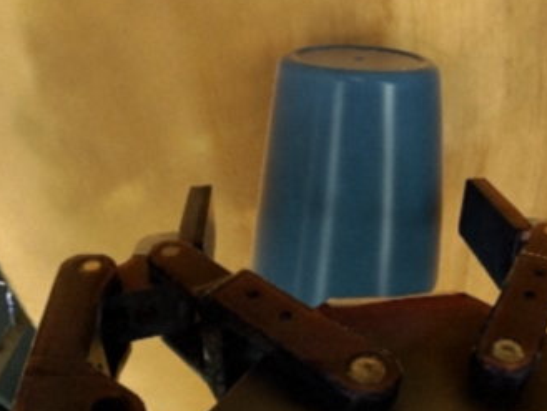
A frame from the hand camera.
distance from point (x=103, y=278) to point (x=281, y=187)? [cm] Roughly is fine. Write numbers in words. Seven centimetres.
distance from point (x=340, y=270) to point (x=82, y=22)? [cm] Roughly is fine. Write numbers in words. Fourteen centimetres.
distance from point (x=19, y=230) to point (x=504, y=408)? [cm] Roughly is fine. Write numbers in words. Twenty-three centimetres.
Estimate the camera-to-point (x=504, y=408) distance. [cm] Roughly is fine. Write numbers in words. Seven centimetres.
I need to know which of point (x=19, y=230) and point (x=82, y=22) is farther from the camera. Point (x=19, y=230).
